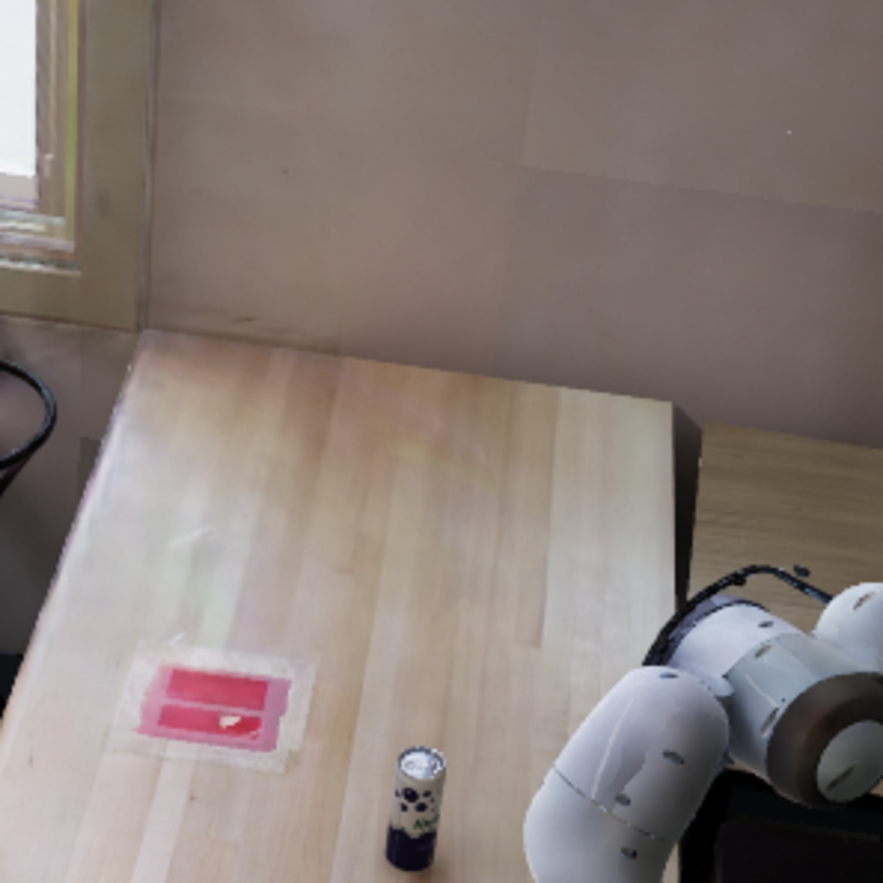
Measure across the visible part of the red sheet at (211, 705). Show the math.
Physical size ≈ 21.0 cm
Opposite edges: (122, 692), (306, 719)
Apparent size = sqrt((306 - 122)^2 + (719 - 692)^2) = 186 px
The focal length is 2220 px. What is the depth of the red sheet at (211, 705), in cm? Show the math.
Depth = focal length * physical size / apparent size = 2220 * 21.0 / 186 = 250.6 cm
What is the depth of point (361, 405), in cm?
304.2
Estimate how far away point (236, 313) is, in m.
3.13
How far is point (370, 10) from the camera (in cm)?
284.5
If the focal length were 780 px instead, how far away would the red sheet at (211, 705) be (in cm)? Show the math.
Depth = focal length * physical size / apparent size = 780 * 21.0 / 186 = 88.1 cm
